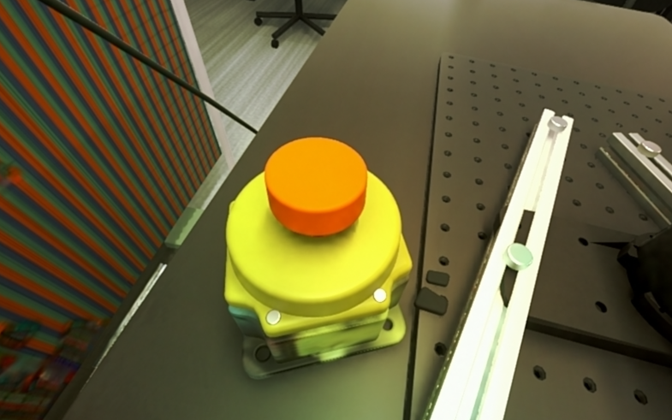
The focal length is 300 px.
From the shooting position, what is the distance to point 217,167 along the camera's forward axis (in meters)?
1.397

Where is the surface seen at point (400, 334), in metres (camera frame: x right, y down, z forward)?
(0.036, 0.066, 0.164)

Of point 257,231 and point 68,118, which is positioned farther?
point 68,118

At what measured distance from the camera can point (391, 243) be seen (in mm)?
132

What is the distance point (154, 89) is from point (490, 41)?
81.4cm

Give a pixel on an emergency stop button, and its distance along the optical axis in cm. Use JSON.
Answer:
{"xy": [312, 226], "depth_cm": 11.2}

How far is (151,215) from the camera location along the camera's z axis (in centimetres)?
93.1

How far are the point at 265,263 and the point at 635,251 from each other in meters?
0.196

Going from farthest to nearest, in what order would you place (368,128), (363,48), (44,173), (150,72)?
(150,72)
(44,173)
(363,48)
(368,128)

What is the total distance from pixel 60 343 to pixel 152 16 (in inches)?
30.18

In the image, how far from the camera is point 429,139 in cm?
27.0

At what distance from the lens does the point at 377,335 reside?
0.156 meters

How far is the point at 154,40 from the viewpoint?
796 mm

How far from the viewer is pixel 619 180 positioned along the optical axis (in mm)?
225

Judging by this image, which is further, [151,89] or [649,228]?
[151,89]

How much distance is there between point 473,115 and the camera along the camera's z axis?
0.274 metres

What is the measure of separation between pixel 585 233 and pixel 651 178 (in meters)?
0.098

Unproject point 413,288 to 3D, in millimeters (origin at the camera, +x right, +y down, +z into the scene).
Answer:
(49, 48, 186)
